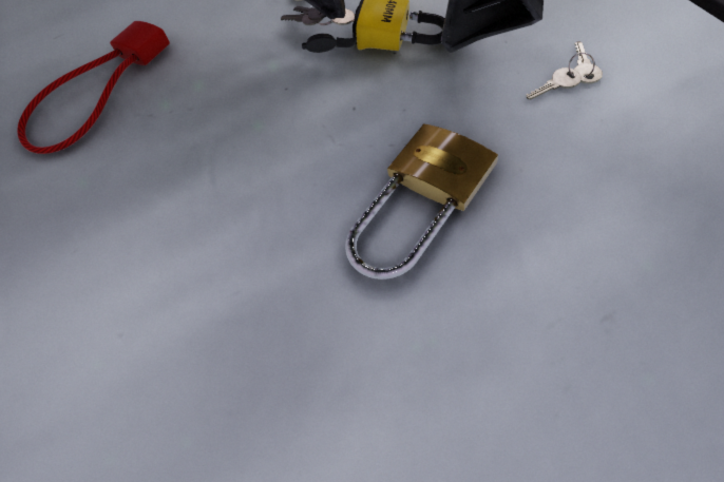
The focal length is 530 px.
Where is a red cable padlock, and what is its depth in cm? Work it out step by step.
Location: (137, 37)
Opposite edges: (26, 148), (150, 24)
Span in the image = sqrt((150 - 26)^2 + (148 - 24)^2) = 175 px
Real span ≈ 13.7 cm
Distance from the camera = focal length * real span / span in the image = 530 * 13.7 / 175 = 41.5 cm
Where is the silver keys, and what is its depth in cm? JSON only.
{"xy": [580, 74], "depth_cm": 38.9}
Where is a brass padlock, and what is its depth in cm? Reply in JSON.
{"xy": [424, 159], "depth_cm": 33.8}
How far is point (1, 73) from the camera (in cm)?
45.1
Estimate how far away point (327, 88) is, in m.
0.407
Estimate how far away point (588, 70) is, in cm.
39.1
